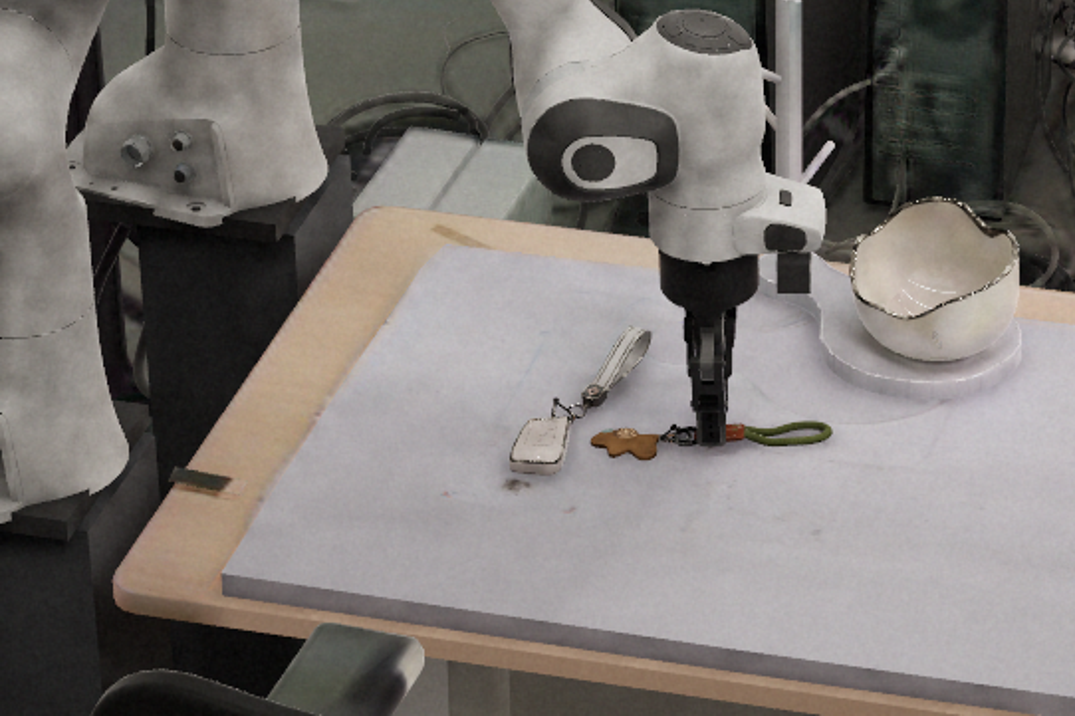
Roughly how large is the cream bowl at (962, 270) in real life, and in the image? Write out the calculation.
Physical span ≈ 13.1 cm
Opposite edges: (851, 278), (1018, 278)
Span in the image = 1018 − 851 = 167 px
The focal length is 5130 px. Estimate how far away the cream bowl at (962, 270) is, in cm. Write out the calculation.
Distance = focal length × physical span ÷ span in the image = 5130 × 13.1 ÷ 167 = 402.4 cm
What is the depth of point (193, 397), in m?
4.342
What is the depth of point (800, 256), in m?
3.811
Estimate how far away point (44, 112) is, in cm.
366.9
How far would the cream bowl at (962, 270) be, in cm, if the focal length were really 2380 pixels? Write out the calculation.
Distance = focal length × physical span ÷ span in the image = 2380 × 13.1 ÷ 167 = 186.7 cm
